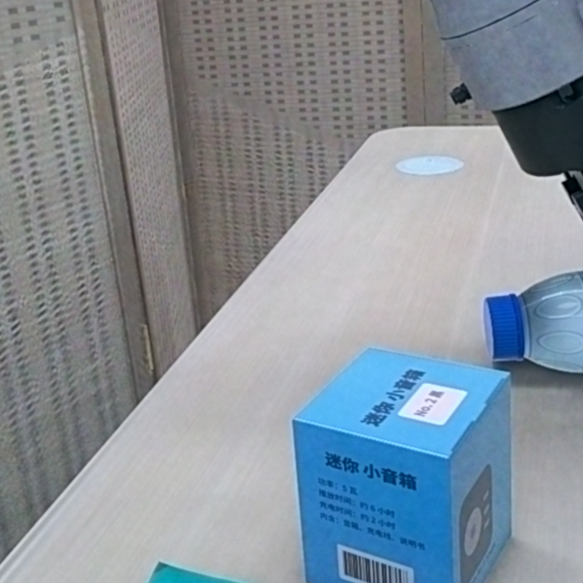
**Question:** Estimate depth: the surface at (x=33, y=519).
Options: 29 in | 129 in | 47 in | 78 in
**Answer:** 47 in

**Question:** Give the depth of the surface at (x=271, y=357) relative to the camera.
Options: 23 in | 82 in | 44 in
**Answer:** 23 in

**Question:** So how far away from us is the small blue box near (x=420, y=524) in this picture?
Options: 110 in | 55 in | 14 in | 27 in
**Answer:** 14 in

**Question:** Measure the straight-line distance from the surface at (x=389, y=78) to the small blue box near (x=420, y=524).
Options: 35 in | 51 in | 74 in
**Answer:** 51 in

**Question:** The surface at (x=48, y=209) nearer to the lens than the surface at (x=389, y=78)?
Options: No | Yes
**Answer:** Yes

**Question:** Looking at this photo, what's the depth of the surface at (x=511, y=229)?
Options: 118 in | 16 in | 31 in | 60 in
**Answer:** 31 in

**Question:** Can you tell if the surface at (x=519, y=317) is more than 9.9 in away from the camera?
Options: Yes | No
**Answer:** Yes

**Question:** What distance is the surface at (x=196, y=469) from the camera at?
Options: 9 in | 19 in | 40 in
**Answer:** 19 in

